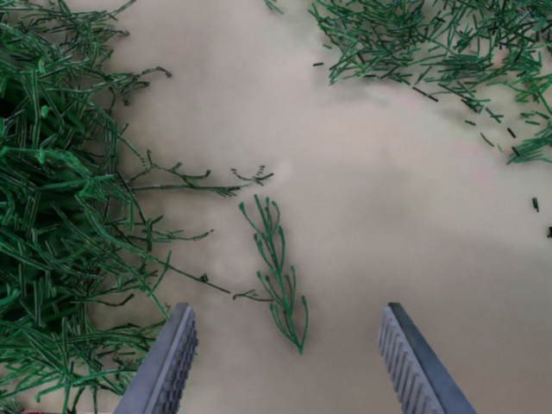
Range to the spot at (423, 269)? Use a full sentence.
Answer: The spot at (423, 269) has a depth from the camera of 9 in.
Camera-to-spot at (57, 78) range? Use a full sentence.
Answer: The spot at (57, 78) appears at a camera distance of 7 in.
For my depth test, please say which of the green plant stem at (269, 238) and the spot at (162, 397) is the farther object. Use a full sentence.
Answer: Comparing the spot at (162, 397) and the green plant stem at (269, 238), the more distant object is the green plant stem at (269, 238).
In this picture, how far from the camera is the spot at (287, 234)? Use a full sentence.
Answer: The distance between the lens and the spot at (287, 234) is 9 in.
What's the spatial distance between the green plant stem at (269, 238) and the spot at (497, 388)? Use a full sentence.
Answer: The direct distance between the green plant stem at (269, 238) and the spot at (497, 388) works out to 8 in.
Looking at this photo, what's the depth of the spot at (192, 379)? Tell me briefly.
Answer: The depth at the spot at (192, 379) is 8 in.
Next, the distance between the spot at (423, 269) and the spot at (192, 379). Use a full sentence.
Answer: The direct distance between the spot at (423, 269) and the spot at (192, 379) works out to 7 in.
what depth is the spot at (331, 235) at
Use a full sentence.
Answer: The spot at (331, 235) appears at a camera distance of 9 in.
